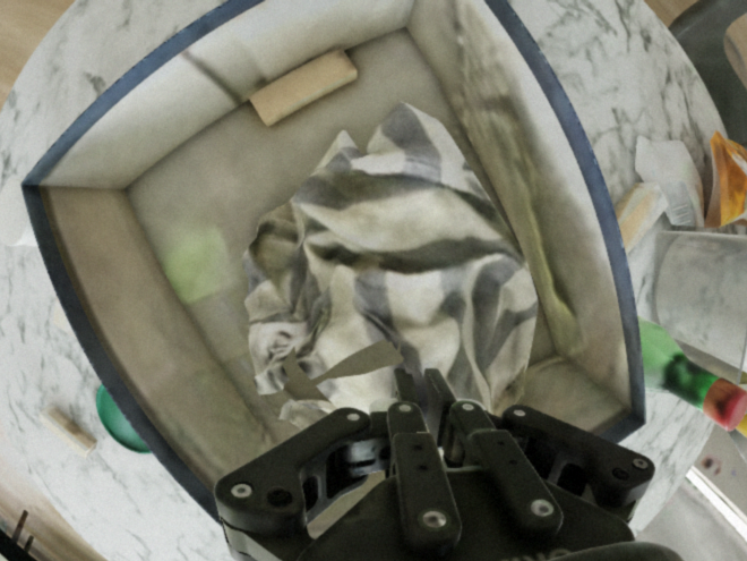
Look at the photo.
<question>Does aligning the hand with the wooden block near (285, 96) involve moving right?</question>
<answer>No</answer>
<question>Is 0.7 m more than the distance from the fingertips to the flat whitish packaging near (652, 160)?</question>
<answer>Yes</answer>
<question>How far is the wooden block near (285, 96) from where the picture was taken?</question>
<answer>0.21 m</answer>
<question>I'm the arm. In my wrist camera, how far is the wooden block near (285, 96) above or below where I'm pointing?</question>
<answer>Up: 0.17 m</answer>
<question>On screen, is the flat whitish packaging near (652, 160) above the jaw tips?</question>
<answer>Yes</answer>
